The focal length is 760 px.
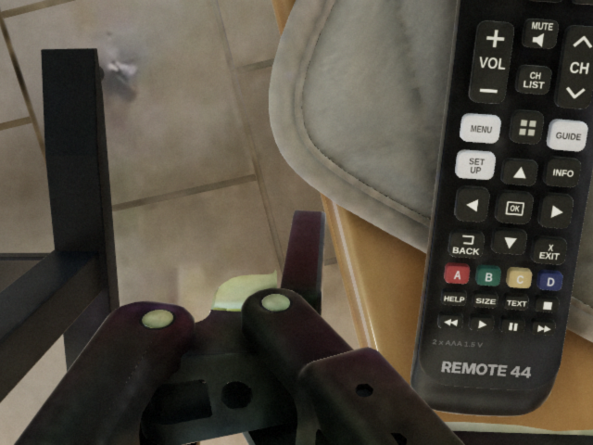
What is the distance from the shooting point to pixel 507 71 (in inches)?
7.83

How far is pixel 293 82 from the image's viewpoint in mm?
229

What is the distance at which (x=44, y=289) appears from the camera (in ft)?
2.89

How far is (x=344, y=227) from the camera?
9.90 inches

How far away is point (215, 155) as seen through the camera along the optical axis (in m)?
1.14

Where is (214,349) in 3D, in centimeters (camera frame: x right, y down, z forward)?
(-1.3, 2.0, 11.9)

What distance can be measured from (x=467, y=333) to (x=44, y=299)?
713 mm

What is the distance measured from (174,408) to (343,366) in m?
0.03

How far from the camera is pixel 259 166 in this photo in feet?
3.73

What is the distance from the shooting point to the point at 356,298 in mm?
259

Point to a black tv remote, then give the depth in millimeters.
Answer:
(529, 244), 213 millimeters

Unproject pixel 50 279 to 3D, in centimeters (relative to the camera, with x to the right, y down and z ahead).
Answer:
(-29.5, 6.8, 91.6)

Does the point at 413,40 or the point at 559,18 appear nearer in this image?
the point at 559,18

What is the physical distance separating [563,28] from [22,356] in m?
0.71

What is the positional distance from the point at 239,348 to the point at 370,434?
0.04 m

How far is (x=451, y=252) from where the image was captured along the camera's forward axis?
21.2cm

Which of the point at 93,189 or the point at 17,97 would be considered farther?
the point at 17,97
